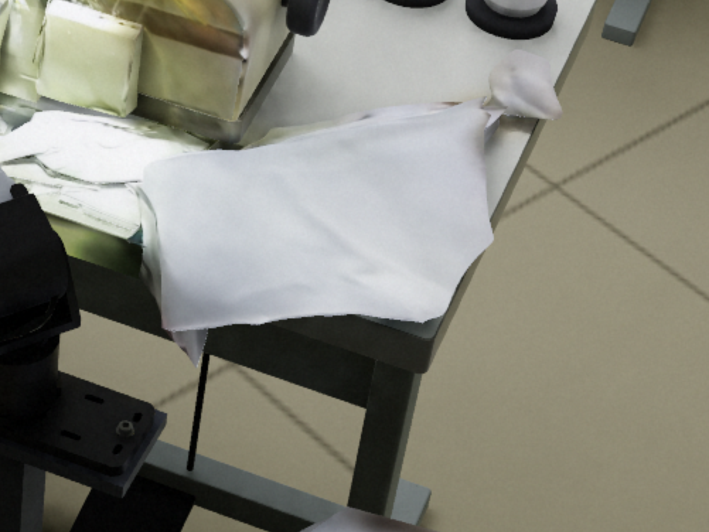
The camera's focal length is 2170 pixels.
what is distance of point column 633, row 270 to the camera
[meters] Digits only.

2.9

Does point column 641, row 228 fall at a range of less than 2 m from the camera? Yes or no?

no

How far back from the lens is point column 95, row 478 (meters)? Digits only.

1.5

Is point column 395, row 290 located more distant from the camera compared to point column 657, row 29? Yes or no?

no

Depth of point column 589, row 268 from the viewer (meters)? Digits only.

2.9

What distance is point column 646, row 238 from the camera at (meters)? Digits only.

3.0

